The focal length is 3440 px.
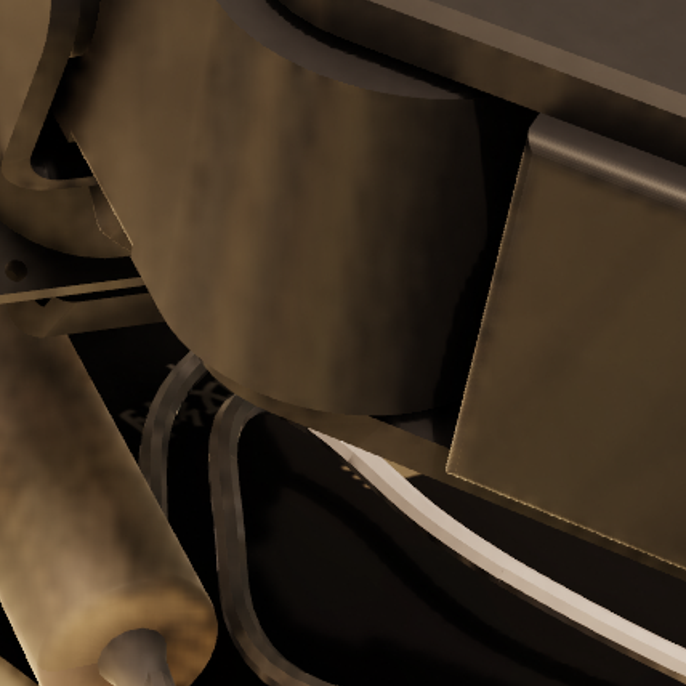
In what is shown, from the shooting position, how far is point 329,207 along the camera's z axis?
0.476 m

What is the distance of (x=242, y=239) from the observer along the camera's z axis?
1.595 feet

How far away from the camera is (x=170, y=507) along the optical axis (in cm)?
70.3

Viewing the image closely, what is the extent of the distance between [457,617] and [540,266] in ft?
0.735

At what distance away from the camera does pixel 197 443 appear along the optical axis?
72.3 cm

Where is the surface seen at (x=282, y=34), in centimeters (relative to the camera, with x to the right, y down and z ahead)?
(-0.8, -4.2, 47.0)

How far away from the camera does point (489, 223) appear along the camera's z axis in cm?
48.3

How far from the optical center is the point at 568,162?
0.456 meters

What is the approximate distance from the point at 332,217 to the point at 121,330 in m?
0.291

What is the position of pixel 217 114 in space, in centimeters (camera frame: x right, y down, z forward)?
(-1.8, -3.2, 48.0)

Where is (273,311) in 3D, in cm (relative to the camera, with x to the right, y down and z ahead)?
(-1.0, -0.4, 49.0)

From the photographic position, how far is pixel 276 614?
26.58 inches

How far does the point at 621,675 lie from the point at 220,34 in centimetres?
23.5

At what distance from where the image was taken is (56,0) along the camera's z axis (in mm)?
512

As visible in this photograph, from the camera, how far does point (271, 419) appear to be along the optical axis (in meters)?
0.735
